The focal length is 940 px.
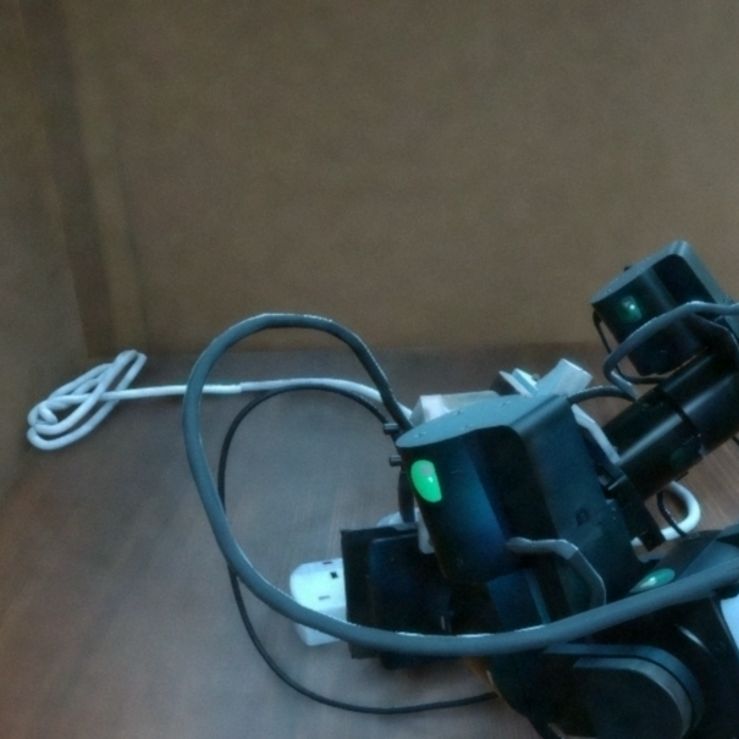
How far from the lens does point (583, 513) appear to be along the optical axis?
348 mm

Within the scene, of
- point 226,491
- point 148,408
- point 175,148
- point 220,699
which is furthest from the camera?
point 175,148

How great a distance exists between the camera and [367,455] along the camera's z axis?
2.612ft

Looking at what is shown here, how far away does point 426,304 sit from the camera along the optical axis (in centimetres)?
102.8

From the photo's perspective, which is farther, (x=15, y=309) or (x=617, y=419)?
(x=15, y=309)

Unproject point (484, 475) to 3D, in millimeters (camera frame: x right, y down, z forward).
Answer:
(43, 40, 347)

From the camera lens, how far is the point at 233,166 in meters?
0.972

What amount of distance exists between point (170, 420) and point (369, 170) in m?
0.325

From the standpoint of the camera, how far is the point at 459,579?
36.1cm

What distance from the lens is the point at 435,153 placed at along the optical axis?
976mm

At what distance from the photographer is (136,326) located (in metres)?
1.022

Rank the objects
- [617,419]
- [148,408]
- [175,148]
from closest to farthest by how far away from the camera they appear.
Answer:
[617,419]
[148,408]
[175,148]

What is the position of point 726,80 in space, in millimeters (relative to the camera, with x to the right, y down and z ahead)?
(363, -294, 962)

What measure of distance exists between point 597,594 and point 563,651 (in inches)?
0.95

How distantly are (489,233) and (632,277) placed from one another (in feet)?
1.432

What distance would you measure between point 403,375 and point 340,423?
130 millimetres

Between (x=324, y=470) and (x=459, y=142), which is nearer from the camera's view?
(x=324, y=470)

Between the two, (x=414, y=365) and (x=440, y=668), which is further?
(x=414, y=365)

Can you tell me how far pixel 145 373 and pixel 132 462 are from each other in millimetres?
206

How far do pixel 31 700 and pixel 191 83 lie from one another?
2.039 feet

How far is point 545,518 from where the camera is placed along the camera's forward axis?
337 mm

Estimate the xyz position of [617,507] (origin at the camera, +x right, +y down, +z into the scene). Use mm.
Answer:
(99, 55, 364)

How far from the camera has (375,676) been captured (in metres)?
0.528
